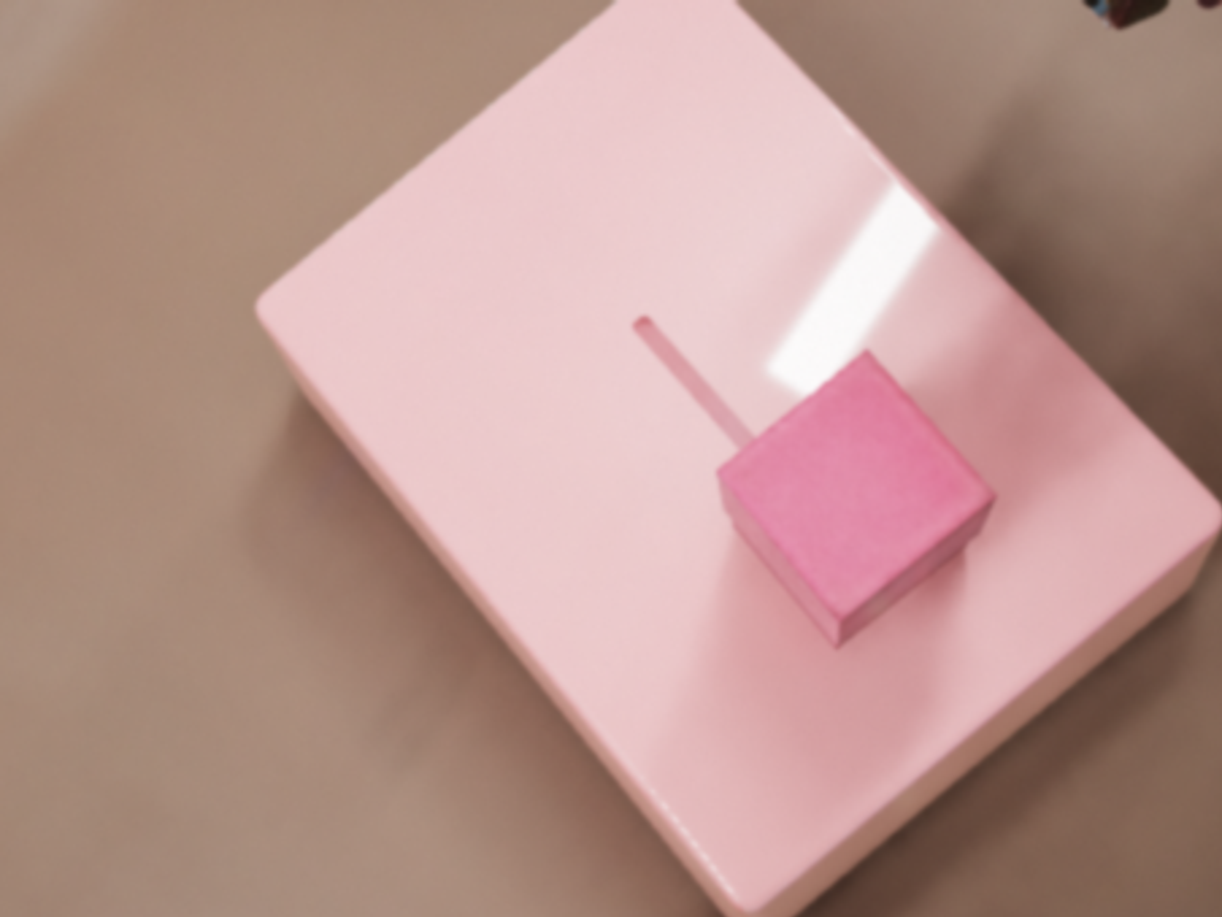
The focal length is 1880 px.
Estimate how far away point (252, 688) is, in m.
0.819
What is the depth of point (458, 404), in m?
0.720
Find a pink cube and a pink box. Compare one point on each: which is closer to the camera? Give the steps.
Pink cube: pixel (912, 504), depth ≈ 56.3 cm
Pink box: pixel (612, 312), depth ≈ 71.7 cm
Comparison: 56.3 < 71.7
Closer to the camera: pink cube
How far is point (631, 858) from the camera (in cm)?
77.5
